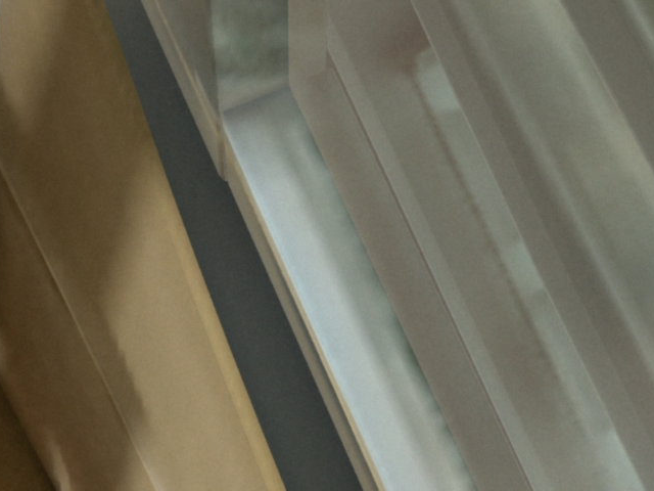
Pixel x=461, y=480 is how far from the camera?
36.2cm
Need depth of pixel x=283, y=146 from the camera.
38.3cm
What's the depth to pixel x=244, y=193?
39.8cm
